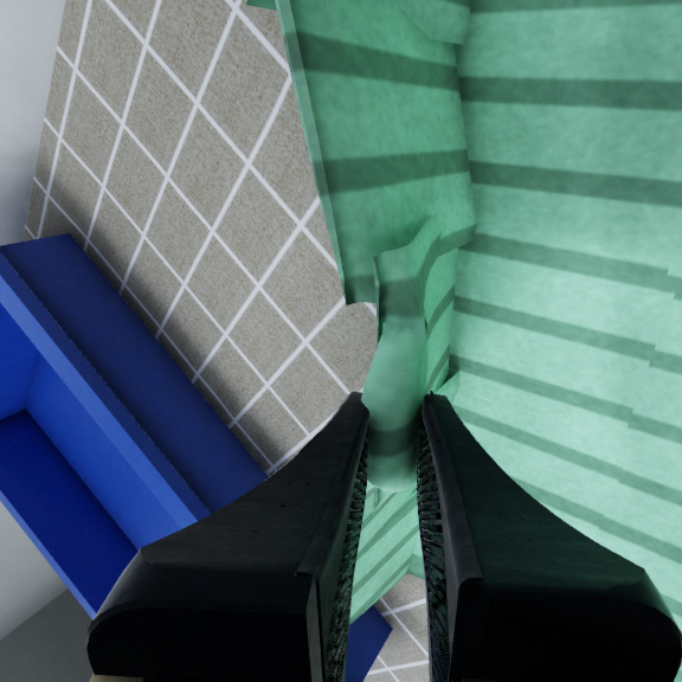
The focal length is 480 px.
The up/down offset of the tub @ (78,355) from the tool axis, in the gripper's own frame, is 5.1 cm down.
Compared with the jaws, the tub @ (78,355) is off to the left.
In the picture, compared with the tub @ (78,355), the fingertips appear lower.
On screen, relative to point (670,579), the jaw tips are higher.
